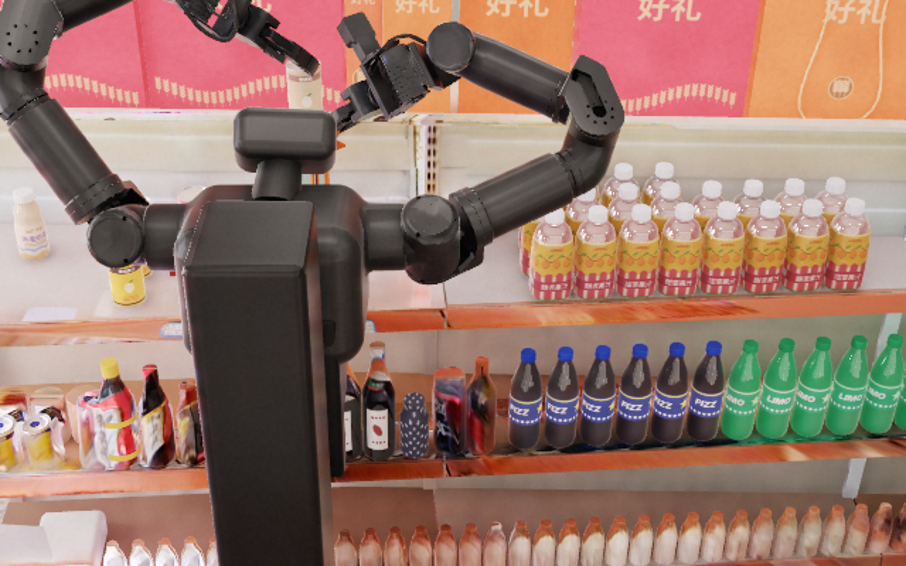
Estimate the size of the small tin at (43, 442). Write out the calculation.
Real size ~ 10.8 cm
Edge pixels: (37, 414), (50, 469)
Size in pixels = sqrt((50 - 37)**2 + (469 - 414)**2) = 57 px
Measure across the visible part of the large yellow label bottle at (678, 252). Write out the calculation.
Real size ~ 17.9 cm
Edge pixels: (674, 297), (684, 202)
Size in pixels = sqrt((684 - 674)**2 + (297 - 202)**2) = 96 px
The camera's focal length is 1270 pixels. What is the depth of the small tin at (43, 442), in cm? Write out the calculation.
Depth = focal length * real size / size in pixels = 1270 * 10.8 / 57 = 240.6 cm
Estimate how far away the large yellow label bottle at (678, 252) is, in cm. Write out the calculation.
Depth = focal length * real size / size in pixels = 1270 * 17.9 / 96 = 236.8 cm
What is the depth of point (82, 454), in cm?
242.5
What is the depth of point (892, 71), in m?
2.422
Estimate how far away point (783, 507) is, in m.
2.855
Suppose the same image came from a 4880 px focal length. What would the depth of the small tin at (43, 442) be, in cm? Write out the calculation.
Depth = focal length * real size / size in pixels = 4880 * 10.8 / 57 = 924.6 cm
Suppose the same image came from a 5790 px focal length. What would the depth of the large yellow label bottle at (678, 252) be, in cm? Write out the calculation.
Depth = focal length * real size / size in pixels = 5790 * 17.9 / 96 = 1079.6 cm
